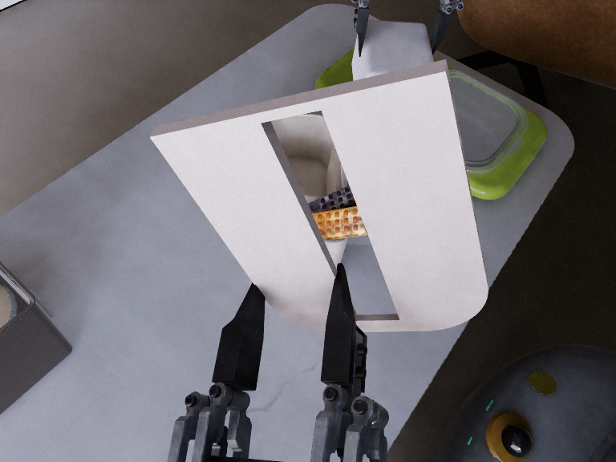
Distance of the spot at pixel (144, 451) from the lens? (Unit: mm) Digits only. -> 488
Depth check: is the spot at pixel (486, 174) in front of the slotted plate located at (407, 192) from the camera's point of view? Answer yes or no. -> no
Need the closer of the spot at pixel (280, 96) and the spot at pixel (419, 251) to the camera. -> spot at pixel (419, 251)
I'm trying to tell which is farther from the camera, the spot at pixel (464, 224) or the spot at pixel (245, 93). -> spot at pixel (245, 93)
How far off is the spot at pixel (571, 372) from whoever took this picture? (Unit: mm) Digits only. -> 690
